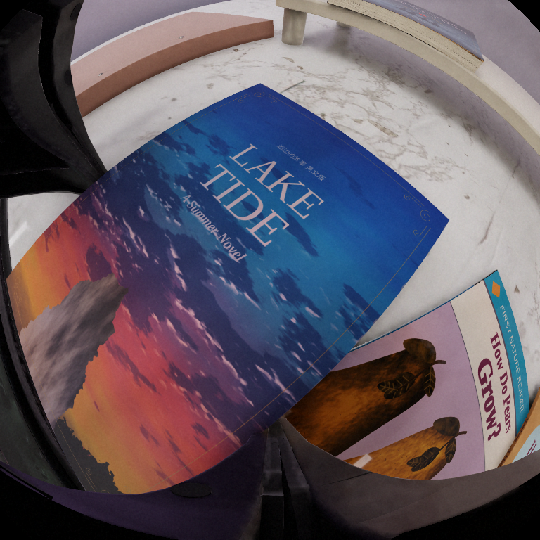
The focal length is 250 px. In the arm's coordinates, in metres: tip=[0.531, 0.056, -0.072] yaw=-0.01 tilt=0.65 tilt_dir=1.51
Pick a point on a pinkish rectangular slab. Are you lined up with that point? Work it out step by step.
Pinkish rectangular slab: pixel (167, 36)
Spot straight below the gripper: (272, 407)
Offset right in the image ≈ -0.124 m
Offset up in the image ≈ 0.347 m
Image right, in the arm's axes = (cos(yaw), sin(yaw)) = (cos(-0.01), sin(-0.01)) = (1.000, -0.010)
Image up, in the arm's axes = (-sin(yaw), cos(yaw)) = (0.010, 1.000)
Move = offset right * image right + offset up * image up = -0.124 * (1.000, -0.010) + 0.347 * (0.010, 1.000) = (-0.121, 0.348) m
Target = tip + move = (0.531, 0.056) + (-0.121, 0.348) = (0.410, 0.404) m
Length of the move = sqrt((-0.121)^2 + 0.348^2) = 0.368 m
Lined up (within 0.02 m)? 0.368 >= 0.02, so no
